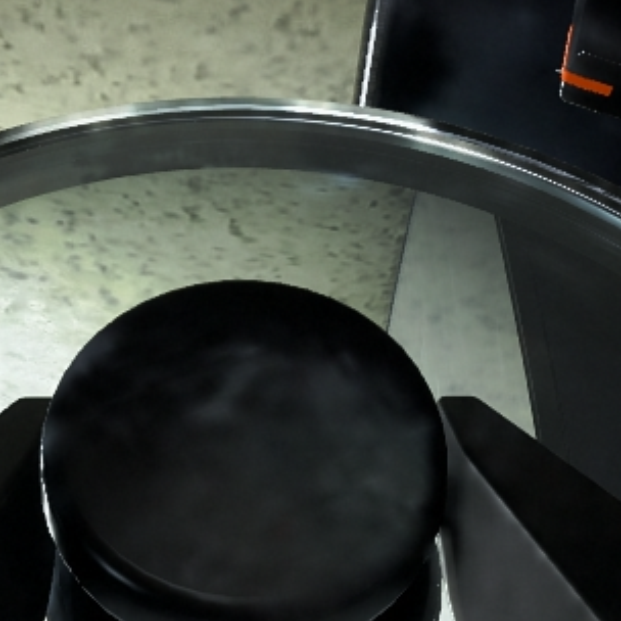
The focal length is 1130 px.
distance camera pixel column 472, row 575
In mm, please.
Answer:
106 mm from the camera.
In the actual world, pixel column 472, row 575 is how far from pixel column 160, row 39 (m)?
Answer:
roughly 0.352 m
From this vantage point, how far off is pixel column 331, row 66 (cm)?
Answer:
43.8 cm, roughly.
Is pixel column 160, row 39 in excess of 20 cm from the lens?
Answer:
Yes.
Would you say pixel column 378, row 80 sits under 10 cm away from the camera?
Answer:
No.
